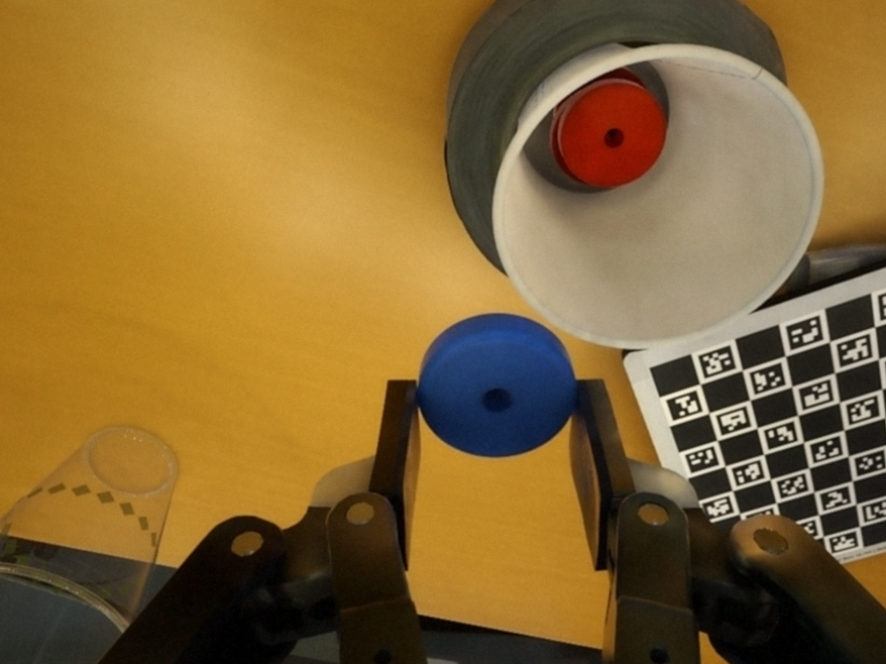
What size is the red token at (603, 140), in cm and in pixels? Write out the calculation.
True size ~ 3.7 cm
Endpoints: (572, 172), (650, 93)
Size in the image = sqrt((650 - 572)**2 + (172 - 93)**2) = 111 px
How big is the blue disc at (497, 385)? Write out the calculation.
True size ~ 3.6 cm
Endpoints: (418, 385), (577, 385)
Size in the image = 577 - 418 = 159 px
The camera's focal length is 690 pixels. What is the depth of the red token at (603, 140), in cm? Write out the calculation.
Depth = focal length * true size / size in the image = 690 * 3.7 / 111 = 23.0 cm
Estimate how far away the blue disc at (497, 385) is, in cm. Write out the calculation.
Depth = focal length * true size / size in the image = 690 * 3.6 / 159 = 15.6 cm
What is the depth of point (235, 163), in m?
0.30
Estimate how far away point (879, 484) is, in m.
0.37
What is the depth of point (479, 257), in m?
0.32
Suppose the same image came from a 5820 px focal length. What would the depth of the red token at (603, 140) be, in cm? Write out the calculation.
Depth = focal length * true size / size in the image = 5820 * 3.7 / 111 = 194.0 cm
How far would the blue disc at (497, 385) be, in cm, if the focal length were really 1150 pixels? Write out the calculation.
Depth = focal length * true size / size in the image = 1150 * 3.6 / 159 = 26.0 cm
